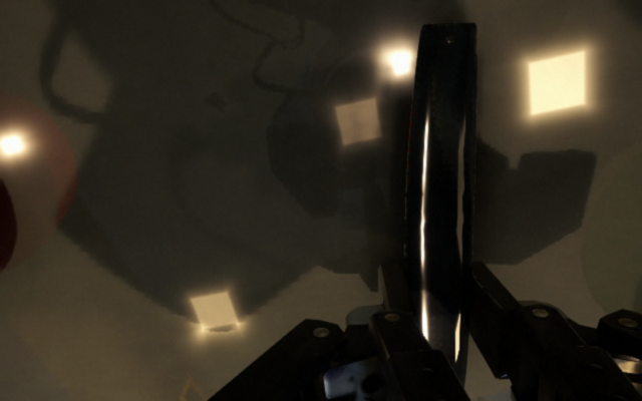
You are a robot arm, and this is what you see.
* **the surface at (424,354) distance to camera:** 4 inches.
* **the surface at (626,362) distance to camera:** 4 inches.
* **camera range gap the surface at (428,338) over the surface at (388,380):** 2 inches.
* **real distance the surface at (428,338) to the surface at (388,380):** 2 inches.
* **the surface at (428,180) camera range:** 6 inches.
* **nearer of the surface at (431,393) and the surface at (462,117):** The surface at (431,393).
